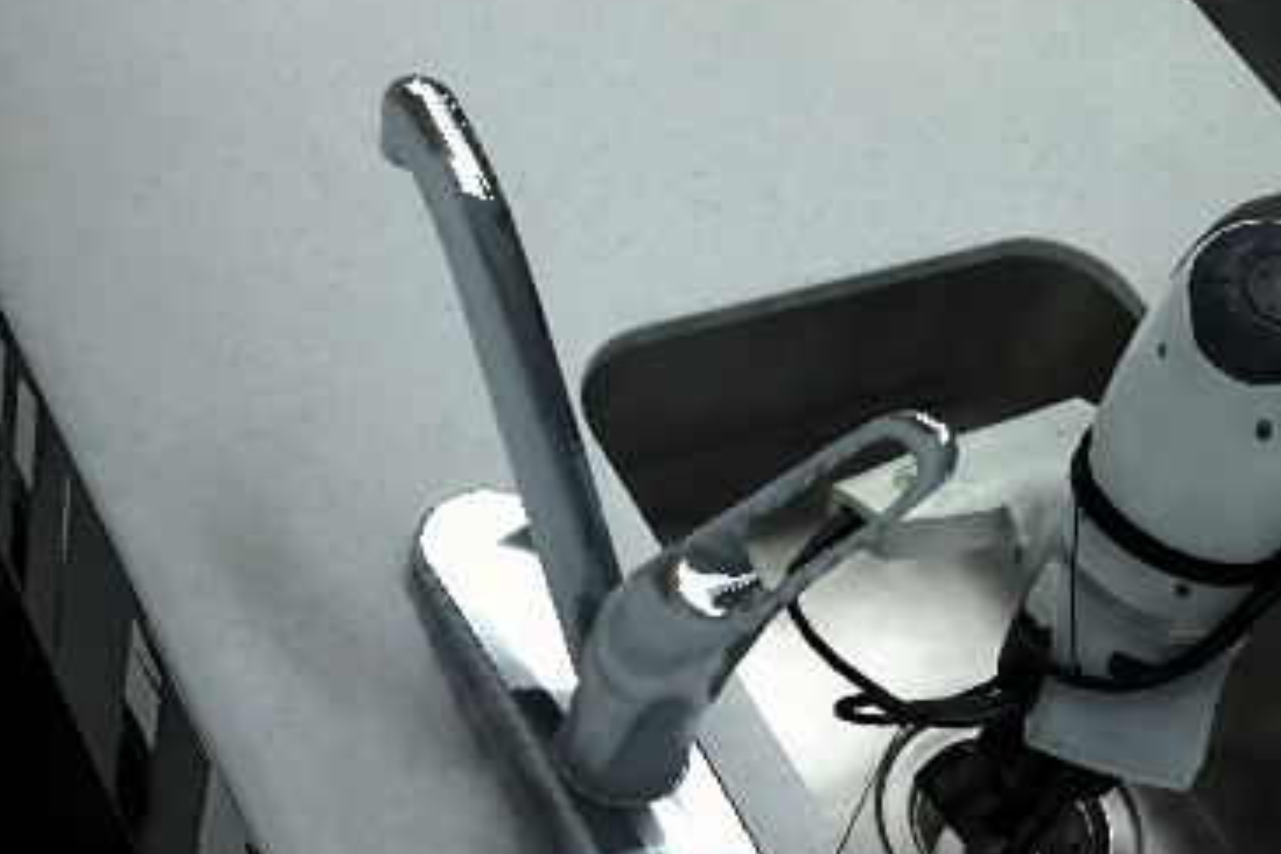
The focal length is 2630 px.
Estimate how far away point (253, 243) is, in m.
1.01
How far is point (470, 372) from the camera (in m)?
1.00
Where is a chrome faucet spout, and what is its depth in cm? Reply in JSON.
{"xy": [488, 253], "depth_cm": 87.0}
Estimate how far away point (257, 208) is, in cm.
102.6
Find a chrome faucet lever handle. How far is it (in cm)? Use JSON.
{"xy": [652, 670], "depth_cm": 81.9}
